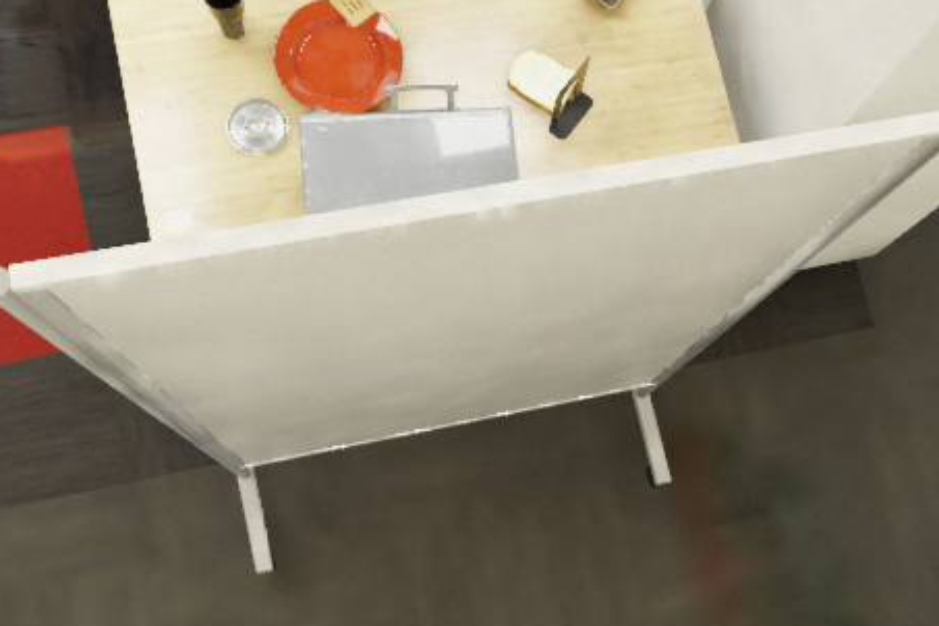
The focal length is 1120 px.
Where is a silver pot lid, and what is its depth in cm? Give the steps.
Location: (251, 125)
Edges: (226, 126), (288, 126)
Span in the image = 288 - 226 = 62 px
Actual span ≈ 12.0 cm
Distance from the camera = focal length * actual span / span in the image = 1120 * 12.0 / 62 = 216.8 cm
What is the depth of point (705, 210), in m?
1.38
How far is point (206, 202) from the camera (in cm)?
219.9
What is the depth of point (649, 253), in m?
1.53
